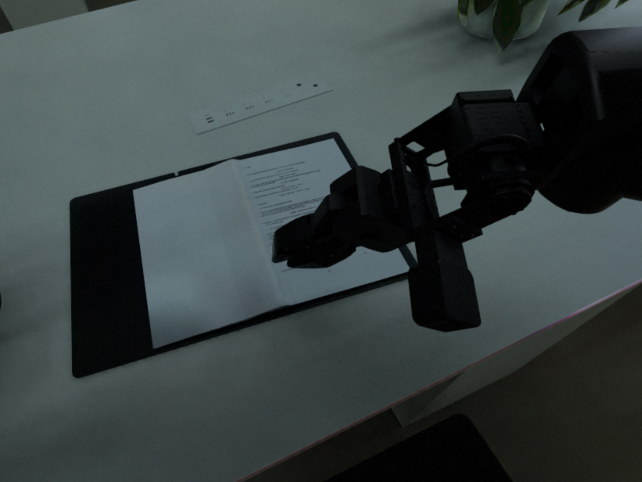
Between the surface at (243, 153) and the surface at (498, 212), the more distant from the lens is the surface at (243, 153).
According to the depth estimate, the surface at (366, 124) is 31 inches from the camera.
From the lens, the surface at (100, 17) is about 40 inches away.
